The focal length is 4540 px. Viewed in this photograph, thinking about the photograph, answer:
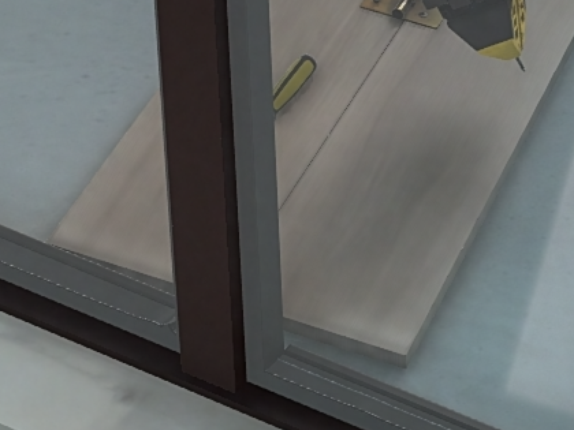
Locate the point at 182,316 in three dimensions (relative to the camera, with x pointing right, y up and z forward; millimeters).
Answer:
(-86, -83, 3729)

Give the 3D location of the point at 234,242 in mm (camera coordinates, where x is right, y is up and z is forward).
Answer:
(-42, -22, 3646)

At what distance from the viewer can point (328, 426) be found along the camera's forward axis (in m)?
3.729

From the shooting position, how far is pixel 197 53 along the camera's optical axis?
11.496 ft

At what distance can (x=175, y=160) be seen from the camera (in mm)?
3603

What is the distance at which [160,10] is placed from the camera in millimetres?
3494

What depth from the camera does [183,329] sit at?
3740 mm

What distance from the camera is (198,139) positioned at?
140.57 inches

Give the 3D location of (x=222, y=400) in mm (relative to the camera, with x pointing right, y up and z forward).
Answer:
(-54, -154, 3760)

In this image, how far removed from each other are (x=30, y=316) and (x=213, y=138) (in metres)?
0.346

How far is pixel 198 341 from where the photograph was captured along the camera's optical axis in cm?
373.9

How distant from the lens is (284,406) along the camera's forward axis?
12.293 feet

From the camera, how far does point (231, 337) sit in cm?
371.2
